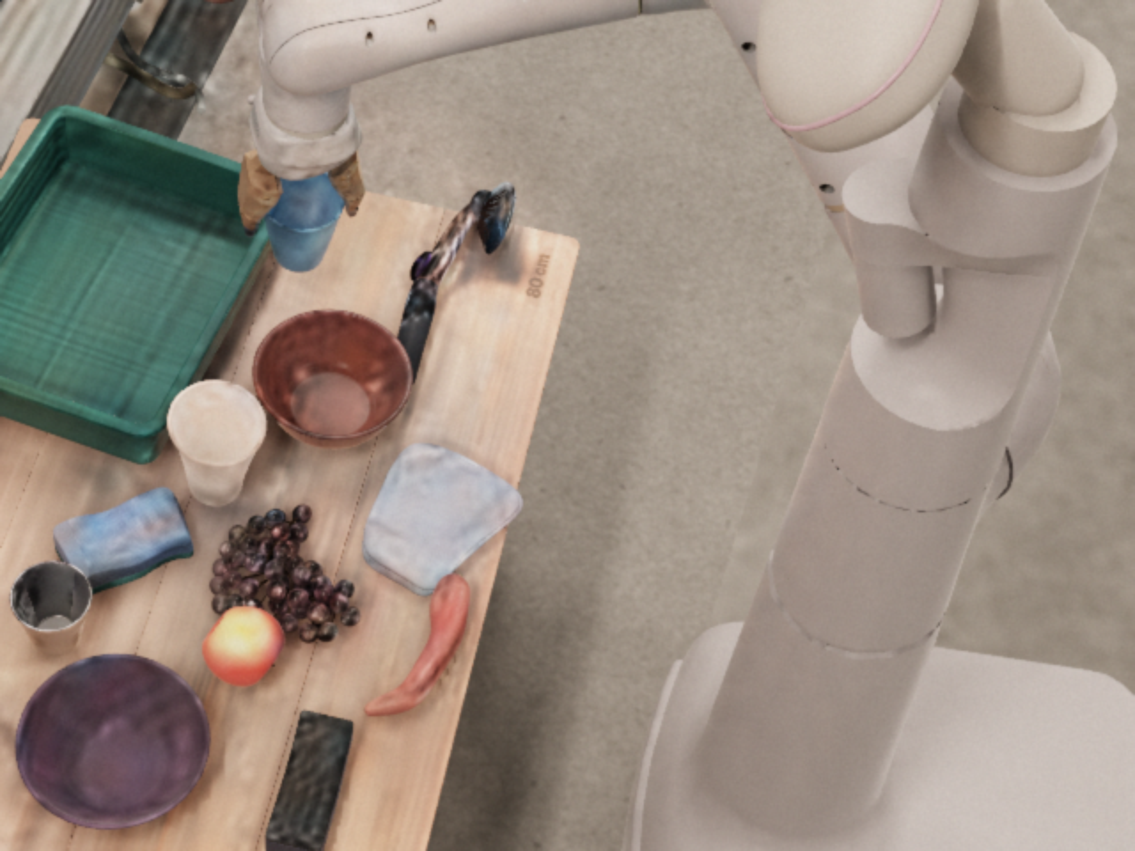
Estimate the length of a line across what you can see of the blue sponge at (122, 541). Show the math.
Physical span: about 6.9 cm
Edge pixels: (111, 509), (136, 579)
Apparent span = sqrt((136 - 111)^2 + (579 - 509)^2) = 74 px
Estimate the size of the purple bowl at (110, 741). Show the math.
Physical span: about 16.6 cm
Edge pixels: (16, 741), (211, 741)
Apparent span = 211 - 16 = 195 px
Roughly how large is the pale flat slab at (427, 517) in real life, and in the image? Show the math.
Physical span: about 11.0 cm
Edge pixels: (380, 489), (478, 548)
Apparent span = sqrt((478 - 380)^2 + (548 - 489)^2) = 114 px
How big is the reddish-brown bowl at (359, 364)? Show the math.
Physical span: about 14.5 cm
Edge pixels: (280, 427), (382, 324)
Apparent span = sqrt((382 - 280)^2 + (427 - 324)^2) = 145 px
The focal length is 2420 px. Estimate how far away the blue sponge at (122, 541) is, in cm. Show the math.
Distance = focal length * physical span / apparent span = 2420 * 6.9 / 74 = 225.6 cm
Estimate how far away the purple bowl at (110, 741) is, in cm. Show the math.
Distance = focal length * physical span / apparent span = 2420 * 16.6 / 195 = 206.0 cm
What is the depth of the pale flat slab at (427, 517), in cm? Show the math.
Distance = focal length * physical span / apparent span = 2420 * 11.0 / 114 = 233.5 cm
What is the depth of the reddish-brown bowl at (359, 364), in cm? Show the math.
Distance = focal length * physical span / apparent span = 2420 * 14.5 / 145 = 242.0 cm
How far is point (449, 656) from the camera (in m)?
2.197
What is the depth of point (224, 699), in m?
2.169
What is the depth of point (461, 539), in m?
2.275
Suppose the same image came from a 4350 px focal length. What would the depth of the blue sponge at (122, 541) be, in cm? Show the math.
Distance = focal length * physical span / apparent span = 4350 * 6.9 / 74 = 405.6 cm
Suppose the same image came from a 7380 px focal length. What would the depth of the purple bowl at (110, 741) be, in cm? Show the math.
Distance = focal length * physical span / apparent span = 7380 * 16.6 / 195 = 628.2 cm
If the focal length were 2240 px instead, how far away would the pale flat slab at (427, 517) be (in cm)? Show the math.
Distance = focal length * physical span / apparent span = 2240 * 11.0 / 114 = 216.1 cm
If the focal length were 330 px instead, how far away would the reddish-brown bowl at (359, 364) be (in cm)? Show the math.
Distance = focal length * physical span / apparent span = 330 * 14.5 / 145 = 33.0 cm
